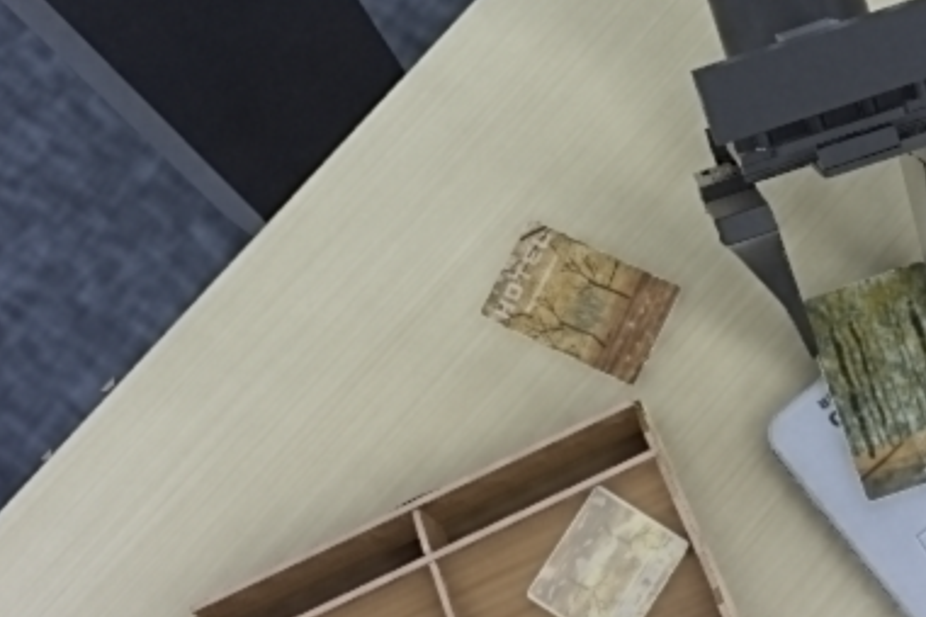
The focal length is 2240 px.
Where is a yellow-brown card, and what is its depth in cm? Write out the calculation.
Pixel: (579, 290)
Edges: (503, 265), (658, 337)
Size in pixels = √((658 - 503)² + (337 - 265)²) = 171 px
Physical size ≈ 7.3 cm
Distance = focal length × physical size / size in pixels = 2240 × 7.3 / 171 = 95.6 cm
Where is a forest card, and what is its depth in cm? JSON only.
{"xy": [893, 370], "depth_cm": 88.6}
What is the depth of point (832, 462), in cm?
87.9
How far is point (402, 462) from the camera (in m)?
0.923
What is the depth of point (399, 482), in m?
0.920
